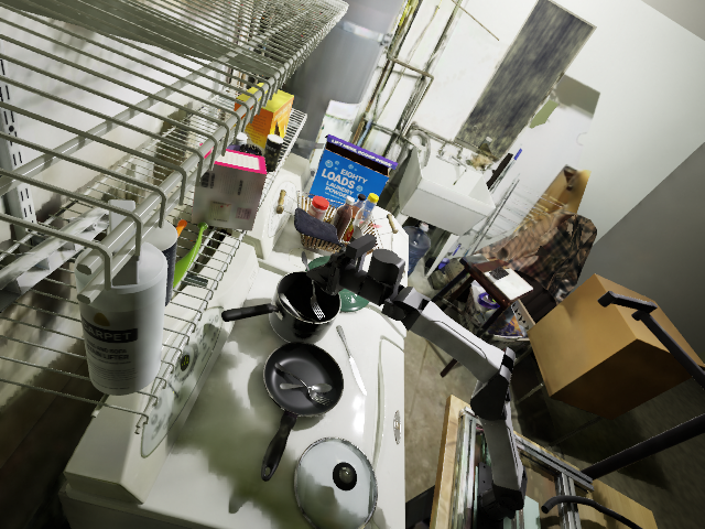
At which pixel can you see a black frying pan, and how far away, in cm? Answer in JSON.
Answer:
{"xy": [324, 366], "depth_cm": 96.8}

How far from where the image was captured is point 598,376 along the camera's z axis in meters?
1.83

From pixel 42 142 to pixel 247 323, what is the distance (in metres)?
0.58

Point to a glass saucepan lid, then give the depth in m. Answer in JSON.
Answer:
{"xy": [321, 484], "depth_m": 0.741}

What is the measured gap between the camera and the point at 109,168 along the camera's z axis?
795 mm

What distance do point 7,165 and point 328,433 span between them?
0.77m

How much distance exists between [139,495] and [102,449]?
10.9 centimetres

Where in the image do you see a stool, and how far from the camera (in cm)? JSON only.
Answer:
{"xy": [499, 312], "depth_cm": 206.8}

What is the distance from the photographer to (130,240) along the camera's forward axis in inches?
7.23

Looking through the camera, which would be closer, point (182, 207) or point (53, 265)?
point (53, 265)

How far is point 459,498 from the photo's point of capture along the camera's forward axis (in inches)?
34.36

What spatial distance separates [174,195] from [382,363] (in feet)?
3.14

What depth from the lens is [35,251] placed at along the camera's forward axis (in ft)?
1.72

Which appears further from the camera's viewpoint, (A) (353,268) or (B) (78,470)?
(A) (353,268)

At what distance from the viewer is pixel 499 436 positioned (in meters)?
0.76

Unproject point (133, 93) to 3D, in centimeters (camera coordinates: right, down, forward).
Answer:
(-47.5, -37.2, 78.2)

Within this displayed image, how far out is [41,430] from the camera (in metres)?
0.93

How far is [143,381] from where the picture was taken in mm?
459

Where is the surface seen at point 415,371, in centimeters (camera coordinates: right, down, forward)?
(41.0, 69.6, 233.0)

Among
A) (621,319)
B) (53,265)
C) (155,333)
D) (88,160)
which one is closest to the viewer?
(155,333)
